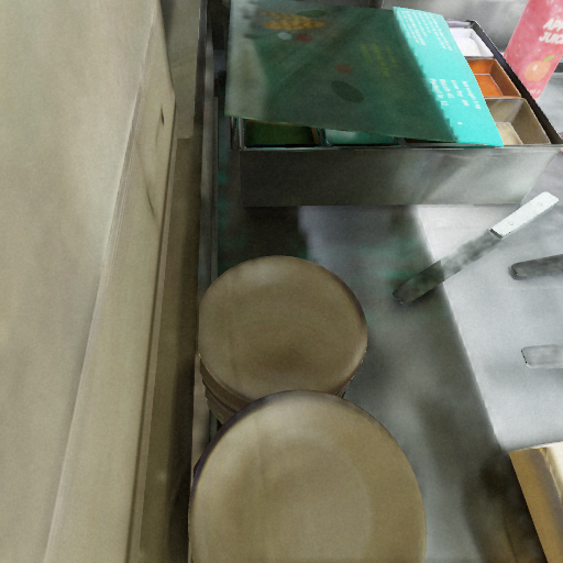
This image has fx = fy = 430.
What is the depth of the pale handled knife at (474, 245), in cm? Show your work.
Physical size ~ 2.8 cm
Endpoints: (470, 239), (481, 257)
Size in the image = sqrt((481 - 470)**2 + (257 - 239)**2) = 21 px
Distance = focal length * physical size / size in the image = 430 * 2.8 / 21 = 57.3 cm
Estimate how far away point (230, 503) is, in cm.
25.7
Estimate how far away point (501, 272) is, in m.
0.544
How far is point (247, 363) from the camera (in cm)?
33.7
